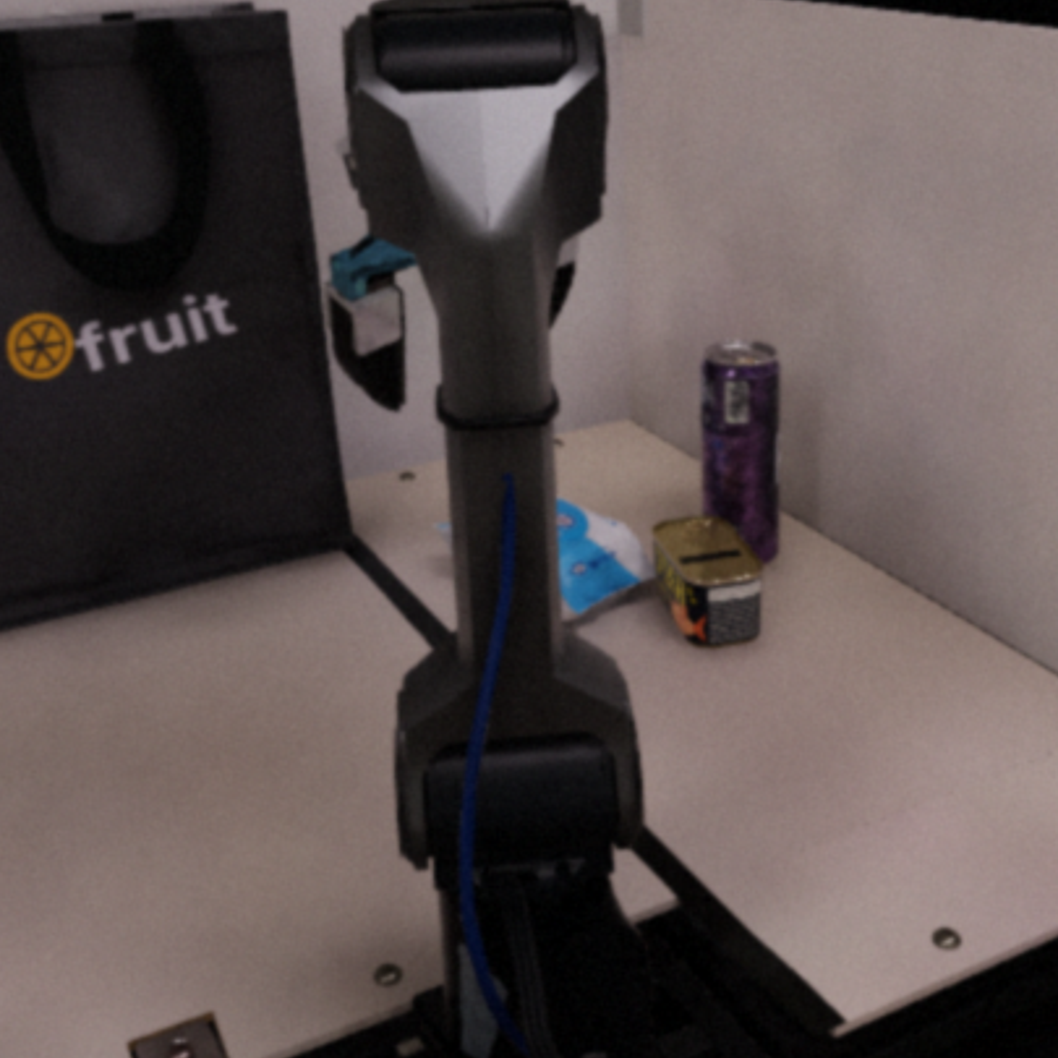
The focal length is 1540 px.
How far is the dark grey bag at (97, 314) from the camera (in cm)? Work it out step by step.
Real span ≈ 41.0 cm
Edge pixels: (59, 15), (134, 600)
Span in pixels = √((134 − 59)² + (600 − 15)²) = 590 px
Depth = focal length × real span ÷ span in pixels = 1540 × 41.0 ÷ 590 = 107.0 cm
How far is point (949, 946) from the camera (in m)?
0.72
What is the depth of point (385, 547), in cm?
116.4
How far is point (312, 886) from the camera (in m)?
0.78
